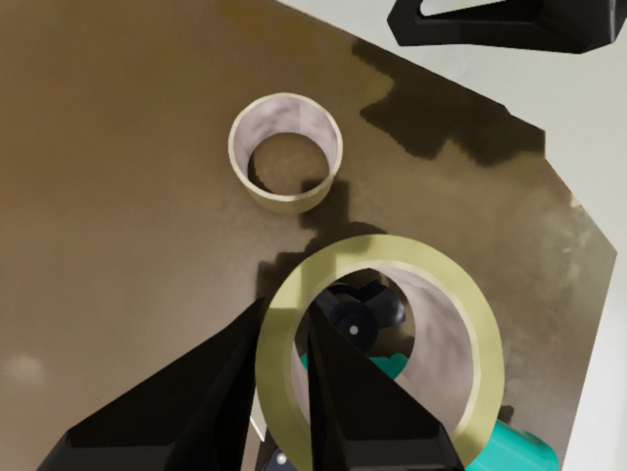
Is it the surface at (471,10) or the beige hollow cylinder seen at (281,116) that's closer to the camera? The surface at (471,10)
Is it the surface at (306,379) or the surface at (302,201) that's closer to the camera? The surface at (306,379)
Is it the surface at (348,345) or the surface at (452,291) that's closer to the camera? The surface at (348,345)
Is it the yellowish tape roll seen at (437,377) or the surface at (275,386) that's closer to the camera? The surface at (275,386)
what's the real distance the yellowish tape roll seen at (437,377) to the beige hollow cylinder seen at (281,116)
Give it in m. 0.209 meters
Tell me how far into the scene the surface at (479,368) sits, measured from the camera. Give it in m. 0.094 meters
If you measured straight from the surface at (348,345) to the surface at (479,368) with a ruler, what would you get in m? 0.067 meters
